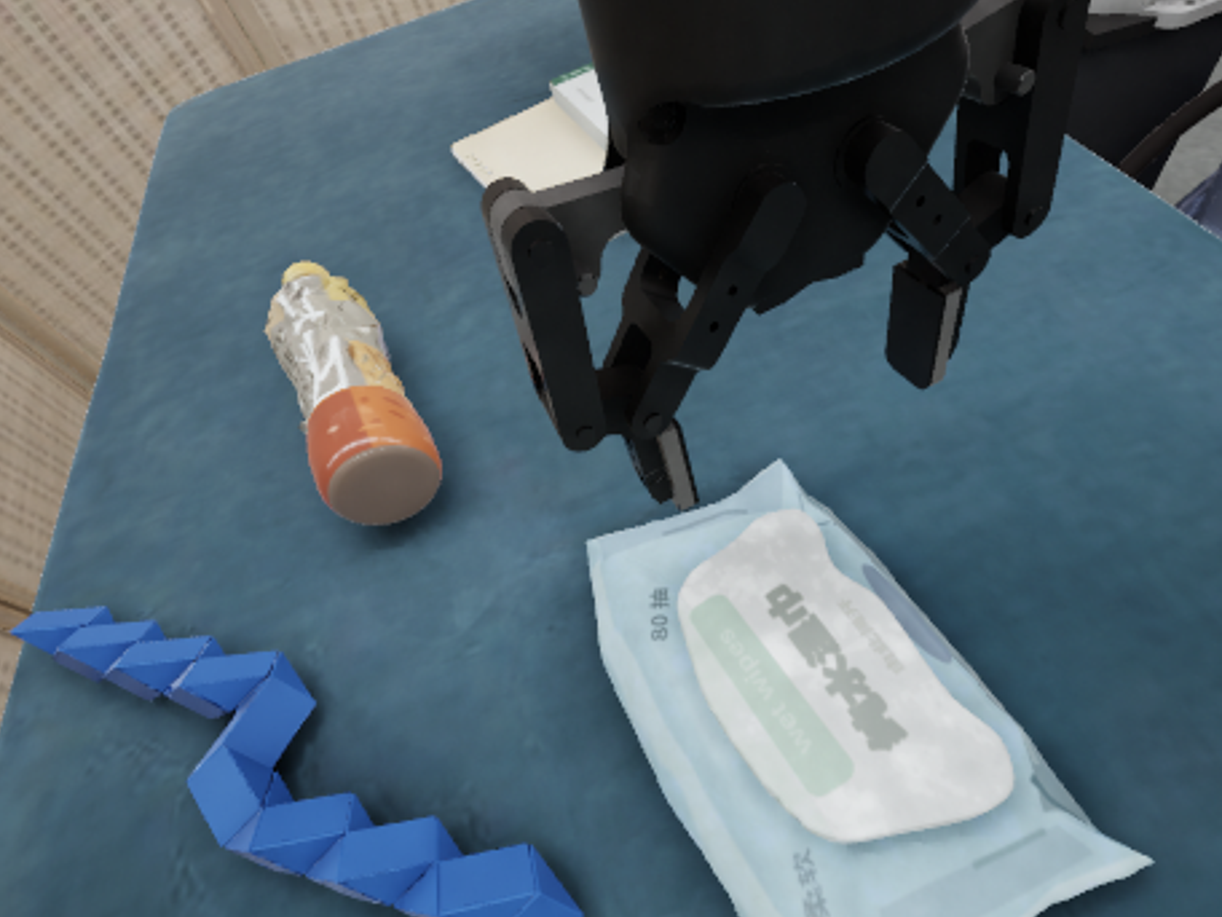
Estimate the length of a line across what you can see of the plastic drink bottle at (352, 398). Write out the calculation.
Physical span ≈ 5.4 cm
Endpoints: (302, 415), (401, 382)
Apparent span = √((401 − 302)² + (415 − 382)²) = 104 px
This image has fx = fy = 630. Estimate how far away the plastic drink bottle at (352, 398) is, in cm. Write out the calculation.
Distance from the camera = focal length × physical span ÷ apparent span = 630 × 5.4 ÷ 104 = 32.7 cm
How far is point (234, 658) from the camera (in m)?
0.291
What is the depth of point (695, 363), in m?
0.154
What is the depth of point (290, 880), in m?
0.256
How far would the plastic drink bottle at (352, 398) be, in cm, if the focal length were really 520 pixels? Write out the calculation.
Distance from the camera = focal length × physical span ÷ apparent span = 520 × 5.4 ÷ 104 = 27.0 cm
